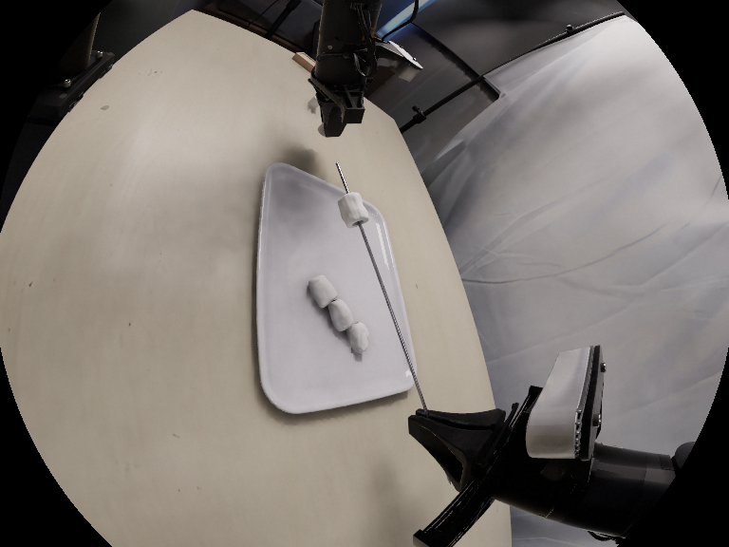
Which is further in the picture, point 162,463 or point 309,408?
point 309,408

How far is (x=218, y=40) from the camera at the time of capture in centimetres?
28.0

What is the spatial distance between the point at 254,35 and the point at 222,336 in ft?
2.144

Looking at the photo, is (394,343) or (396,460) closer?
(396,460)

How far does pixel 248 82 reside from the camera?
0.296 m

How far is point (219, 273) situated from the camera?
0.597 ft

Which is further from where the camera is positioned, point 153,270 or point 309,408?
point 309,408

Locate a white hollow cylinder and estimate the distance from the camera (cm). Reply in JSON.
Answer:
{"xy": [355, 205], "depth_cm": 19.0}

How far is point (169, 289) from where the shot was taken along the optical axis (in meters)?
0.147

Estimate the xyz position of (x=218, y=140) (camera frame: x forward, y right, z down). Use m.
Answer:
(0.224, -0.160, -0.147)

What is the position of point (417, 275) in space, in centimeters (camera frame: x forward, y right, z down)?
(40.5, 8.4, 0.4)

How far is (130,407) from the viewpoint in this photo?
0.314ft

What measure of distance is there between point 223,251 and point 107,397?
0.147 m

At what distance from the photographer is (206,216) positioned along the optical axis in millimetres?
189

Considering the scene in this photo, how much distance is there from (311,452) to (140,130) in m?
0.336

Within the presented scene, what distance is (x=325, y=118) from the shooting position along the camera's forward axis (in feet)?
0.891

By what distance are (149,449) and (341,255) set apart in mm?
256

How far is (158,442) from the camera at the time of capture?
9.9cm
